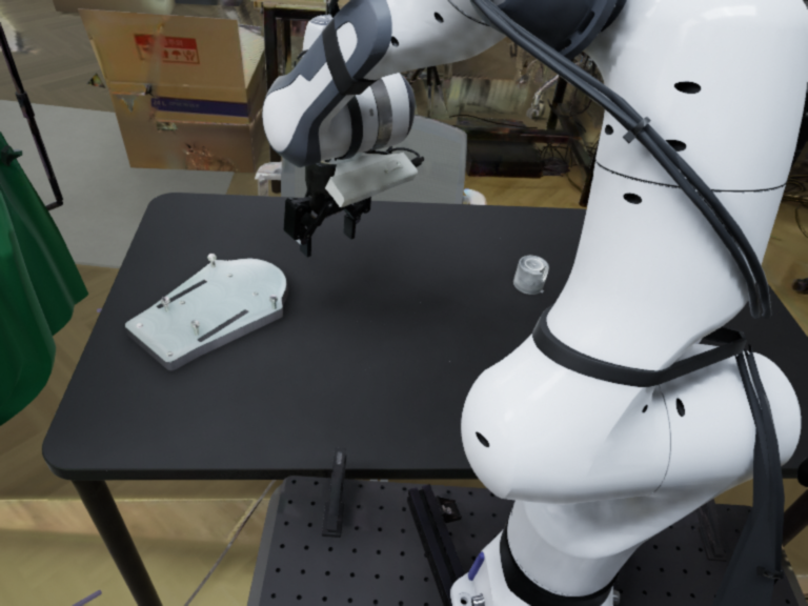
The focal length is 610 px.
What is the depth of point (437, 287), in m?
1.174
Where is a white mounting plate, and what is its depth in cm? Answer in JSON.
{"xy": [201, 320], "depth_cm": 102.9}
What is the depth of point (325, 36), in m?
0.577
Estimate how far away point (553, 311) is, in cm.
43.2
